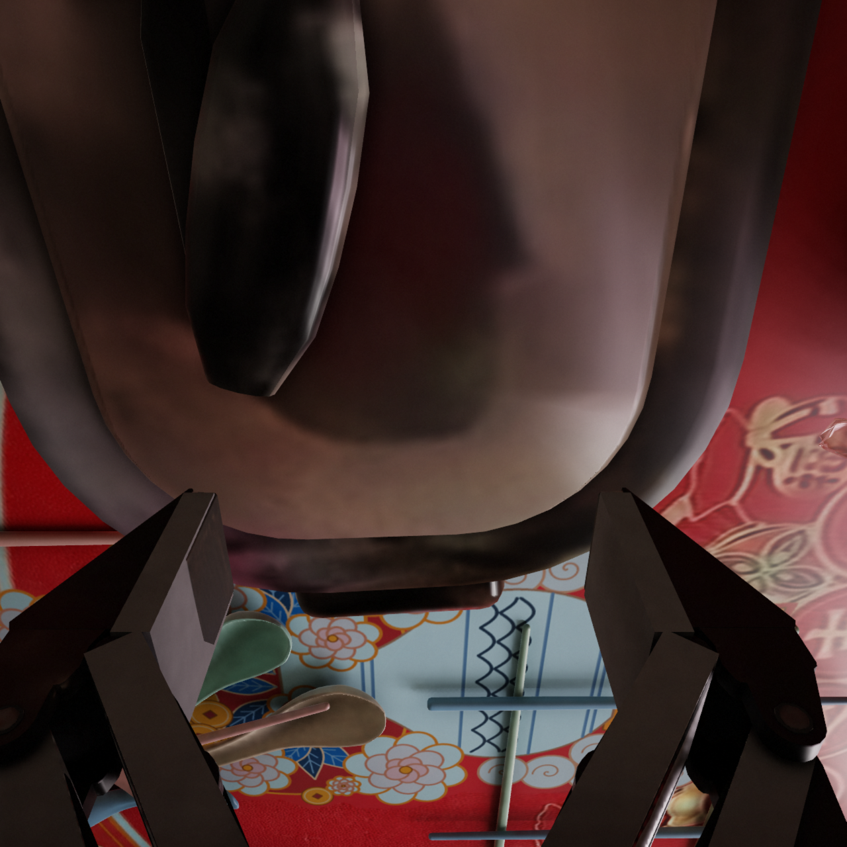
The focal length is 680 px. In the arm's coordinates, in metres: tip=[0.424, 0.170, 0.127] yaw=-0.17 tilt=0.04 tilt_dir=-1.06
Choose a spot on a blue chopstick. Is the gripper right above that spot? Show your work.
Blue chopstick: at (482, 703)
Spot straight below the gripper: (407, 425)
Gap right in the picture ≈ 0.036 m
Gap up in the picture ≈ -0.212 m
Picture right, in the arm's axes = (cos(yaw), sin(yaw)) = (cos(-0.17), sin(-0.17)) = (0.986, -0.169)
Picture up, in the arm's axes = (-sin(yaw), cos(yaw)) = (0.169, 0.986)
Move = gap right · picture right + gap up · picture up = 0.036 · (0.986, -0.169) + (-0.212) · (0.169, 0.986) = (0.000, -0.215) m
Goal = tip + move = (0.424, 0.170) + (0.000, -0.215) = (0.424, -0.045) m
Length of the move = √(0.000² + (-0.215)²) = 0.215 m
Lined up (within 0.02 m)? 0.215 ≥ 0.02, so no
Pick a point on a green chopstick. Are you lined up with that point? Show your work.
Green chopstick: at (509, 757)
Spot straight below the gripper: (407, 425)
Gap right in the picture ≈ 0.054 m
Gap up in the picture ≈ -0.267 m
Picture right, in the arm's axes = (cos(yaw), sin(yaw)) = (cos(-0.17), sin(-0.17)) = (0.986, -0.169)
Picture up, in the arm's axes = (-sin(yaw), cos(yaw)) = (0.169, 0.986)
Move = gap right · picture right + gap up · picture up = 0.054 · (0.986, -0.169) + (-0.267) · (0.169, 0.986) = (0.008, -0.272) m
Goal = tip + move = (0.424, 0.170) + (0.008, -0.272) = (0.432, -0.102) m
Length of the move = √(0.008² + (-0.272)²) = 0.272 m
Lined up (within 0.02 m)? 0.272 ≥ 0.02, so no
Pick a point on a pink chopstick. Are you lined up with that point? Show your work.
Pink chopstick: at (207, 738)
Spot straight below the gripper: (407, 425)
Gap right in the picture ≈ -0.105 m
Gap up in the picture ≈ -0.225 m
Picture right, in the arm's axes = (cos(yaw), sin(yaw)) = (cos(-0.17), sin(-0.17)) = (0.986, -0.169)
Picture up, in the arm's axes = (-sin(yaw), cos(yaw)) = (0.169, 0.986)
Move = gap right · picture right + gap up · picture up = -0.105 · (0.986, -0.169) + (-0.225) · (0.169, 0.986) = (-0.142, -0.204) m
Goal = tip + move = (0.424, 0.170) + (-0.142, -0.204) = (0.282, -0.034) m
Length of the move = √((-0.142)² + (-0.204)²) = 0.249 m
Lined up (within 0.02 m)? 0.249 ≥ 0.02, so no
